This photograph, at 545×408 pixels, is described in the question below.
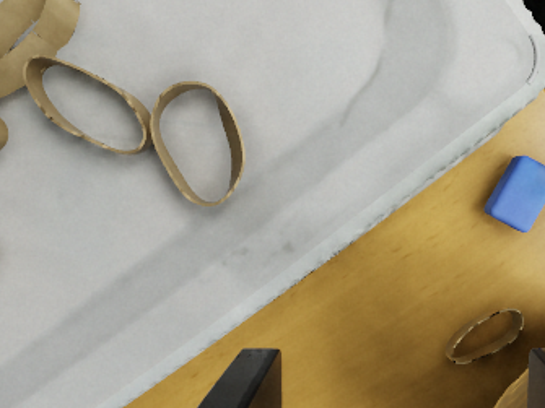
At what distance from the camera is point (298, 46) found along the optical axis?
22.1 centimetres

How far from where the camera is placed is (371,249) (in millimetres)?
372

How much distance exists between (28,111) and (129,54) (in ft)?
0.16

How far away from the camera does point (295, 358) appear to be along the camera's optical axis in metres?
0.39

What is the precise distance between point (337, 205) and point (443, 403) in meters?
0.22

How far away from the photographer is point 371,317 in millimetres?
375

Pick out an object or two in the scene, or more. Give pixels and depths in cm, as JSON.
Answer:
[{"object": "rubber band", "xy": [487, 351], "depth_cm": 34.8}]

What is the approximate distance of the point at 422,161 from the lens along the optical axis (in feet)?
0.68

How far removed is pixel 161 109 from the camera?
9.16 inches

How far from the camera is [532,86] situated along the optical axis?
197 millimetres

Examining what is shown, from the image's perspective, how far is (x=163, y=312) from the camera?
0.772 ft

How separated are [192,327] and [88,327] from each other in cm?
4.4

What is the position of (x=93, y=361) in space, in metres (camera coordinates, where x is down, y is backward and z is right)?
(0.065, -0.243, -0.070)

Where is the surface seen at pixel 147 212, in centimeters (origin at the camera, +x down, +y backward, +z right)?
(0.4, -23.9, -4.8)
